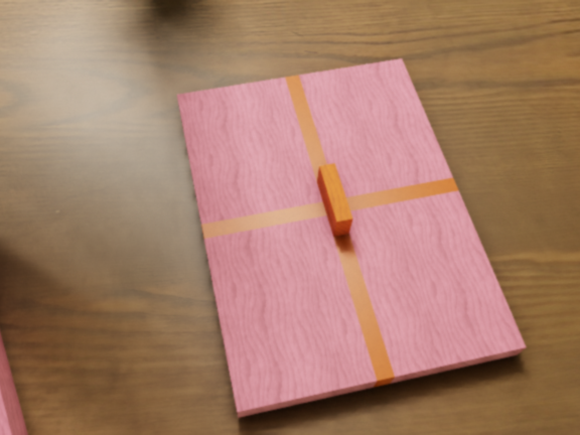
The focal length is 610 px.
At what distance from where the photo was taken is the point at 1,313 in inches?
19.59

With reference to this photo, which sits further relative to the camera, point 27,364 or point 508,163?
point 508,163

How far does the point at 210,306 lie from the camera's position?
0.509 metres

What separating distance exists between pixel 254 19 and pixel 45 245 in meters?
0.329

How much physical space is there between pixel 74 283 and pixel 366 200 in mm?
260

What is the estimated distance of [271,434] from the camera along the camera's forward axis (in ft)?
1.515

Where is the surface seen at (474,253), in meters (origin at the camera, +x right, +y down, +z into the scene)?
(0.155, 0.030, 0.520)

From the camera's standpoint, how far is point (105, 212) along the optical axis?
547 millimetres

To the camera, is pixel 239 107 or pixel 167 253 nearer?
pixel 167 253

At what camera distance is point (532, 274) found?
53.6 centimetres

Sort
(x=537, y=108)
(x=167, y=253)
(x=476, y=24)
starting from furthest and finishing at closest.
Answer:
1. (x=476, y=24)
2. (x=537, y=108)
3. (x=167, y=253)

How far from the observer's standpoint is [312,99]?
23.35 inches

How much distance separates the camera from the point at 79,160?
22.55 inches

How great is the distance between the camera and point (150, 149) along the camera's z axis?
1.910 feet

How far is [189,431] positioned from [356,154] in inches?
10.96

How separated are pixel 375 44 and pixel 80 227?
35.9 centimetres

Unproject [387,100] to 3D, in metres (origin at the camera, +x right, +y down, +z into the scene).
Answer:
(0.094, -0.114, 0.596)
